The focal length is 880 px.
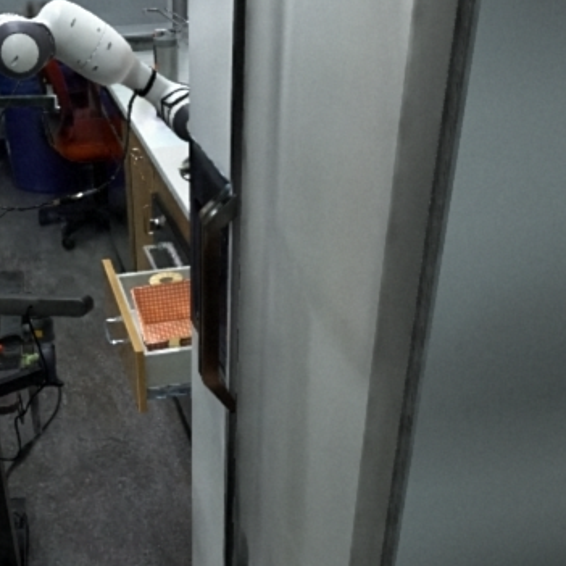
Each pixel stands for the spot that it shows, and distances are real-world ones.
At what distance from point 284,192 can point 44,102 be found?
4.094 ft

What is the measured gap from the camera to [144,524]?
8.155 ft

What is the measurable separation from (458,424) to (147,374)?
99.1 centimetres

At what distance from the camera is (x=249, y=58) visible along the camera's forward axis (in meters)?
1.13

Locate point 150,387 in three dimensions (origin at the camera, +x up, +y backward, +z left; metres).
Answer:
(-0.220, -1.818, 0.278)

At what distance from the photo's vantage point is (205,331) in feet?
4.26

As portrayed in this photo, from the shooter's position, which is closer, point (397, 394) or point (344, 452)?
point (397, 394)

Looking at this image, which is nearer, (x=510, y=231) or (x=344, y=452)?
(x=510, y=231)

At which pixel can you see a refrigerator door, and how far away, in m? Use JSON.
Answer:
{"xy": [316, 203], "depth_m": 0.954}

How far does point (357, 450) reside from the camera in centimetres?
91.5

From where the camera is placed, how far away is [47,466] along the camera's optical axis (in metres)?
2.71

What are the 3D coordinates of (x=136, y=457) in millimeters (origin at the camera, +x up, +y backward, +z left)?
(-560, -2766, 472)

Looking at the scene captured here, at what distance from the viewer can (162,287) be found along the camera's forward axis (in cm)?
205.6

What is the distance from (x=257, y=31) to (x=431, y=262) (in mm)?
418

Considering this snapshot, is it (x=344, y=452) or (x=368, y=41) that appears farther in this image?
(x=344, y=452)

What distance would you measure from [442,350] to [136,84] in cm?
122.0

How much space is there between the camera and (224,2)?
120.7 centimetres

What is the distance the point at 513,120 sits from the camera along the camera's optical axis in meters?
0.79
